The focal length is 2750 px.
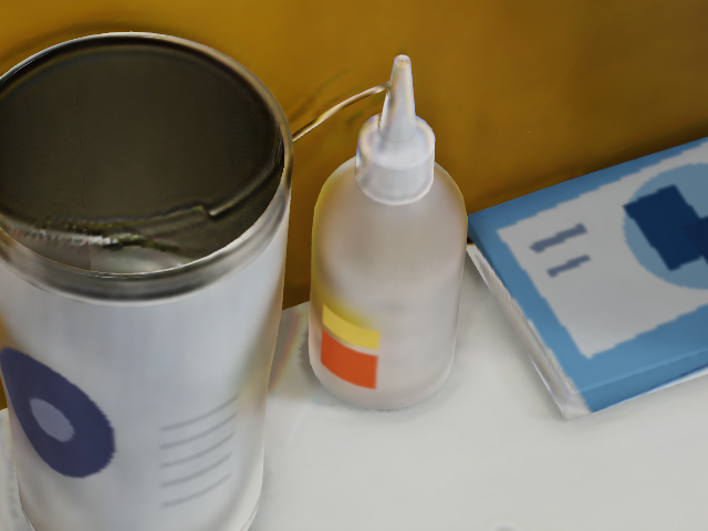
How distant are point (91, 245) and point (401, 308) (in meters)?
0.10

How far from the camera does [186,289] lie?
747mm

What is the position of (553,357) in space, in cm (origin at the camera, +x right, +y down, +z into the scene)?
(6.6, 3.1, 91.2)

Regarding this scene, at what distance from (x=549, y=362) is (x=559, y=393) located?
0.43 inches

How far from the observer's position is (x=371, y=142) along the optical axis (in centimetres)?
84.3

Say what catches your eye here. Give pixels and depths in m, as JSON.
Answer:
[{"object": "white tumbler", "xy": [113, 253], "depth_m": 0.861}, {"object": "small translucent squeeze bottle", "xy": [403, 309], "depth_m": 0.873}]

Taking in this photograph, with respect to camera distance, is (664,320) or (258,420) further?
(664,320)

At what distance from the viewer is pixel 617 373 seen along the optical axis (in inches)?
35.79

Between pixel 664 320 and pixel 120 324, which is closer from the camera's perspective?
pixel 120 324

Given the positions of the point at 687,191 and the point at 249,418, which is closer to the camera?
the point at 249,418

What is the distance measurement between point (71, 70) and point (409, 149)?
110 millimetres

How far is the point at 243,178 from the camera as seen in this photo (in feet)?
2.68

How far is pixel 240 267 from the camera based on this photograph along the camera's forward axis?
755mm

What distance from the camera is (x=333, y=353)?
2.956ft

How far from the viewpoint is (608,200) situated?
957 millimetres

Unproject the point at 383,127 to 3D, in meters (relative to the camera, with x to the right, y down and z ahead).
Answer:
(0.009, -0.042, 0.838)

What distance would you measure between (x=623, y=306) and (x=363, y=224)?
0.12 m

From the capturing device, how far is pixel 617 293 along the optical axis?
3.053 feet
